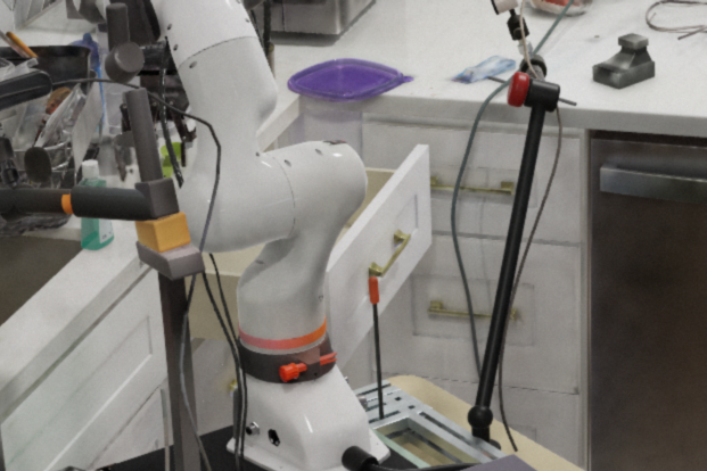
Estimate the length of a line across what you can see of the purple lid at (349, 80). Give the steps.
Physical span ≈ 21.0 cm
Endpoints: (288, 80), (412, 80)
Span in the image = 412 − 288 = 124 px
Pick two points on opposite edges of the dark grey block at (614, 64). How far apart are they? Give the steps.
Physical span ≈ 10.0 cm
Endpoints: (592, 72), (648, 53)
Span in the image = √((648 − 592)² + (72 − 53)²) = 59 px
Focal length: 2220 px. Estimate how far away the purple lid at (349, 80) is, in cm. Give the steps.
Depth = focal length × physical span / span in the image = 2220 × 21.0 / 124 = 376.0 cm
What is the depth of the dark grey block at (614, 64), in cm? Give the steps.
Depth = focal length × physical span / span in the image = 2220 × 10.0 / 59 = 376.3 cm
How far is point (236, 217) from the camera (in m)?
2.699
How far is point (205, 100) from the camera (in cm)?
275.6
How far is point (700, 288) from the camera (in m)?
3.655
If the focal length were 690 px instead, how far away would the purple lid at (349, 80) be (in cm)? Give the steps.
Depth = focal length × physical span / span in the image = 690 × 21.0 / 124 = 116.9 cm
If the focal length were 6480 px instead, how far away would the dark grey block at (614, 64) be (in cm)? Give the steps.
Depth = focal length × physical span / span in the image = 6480 × 10.0 / 59 = 1098.3 cm
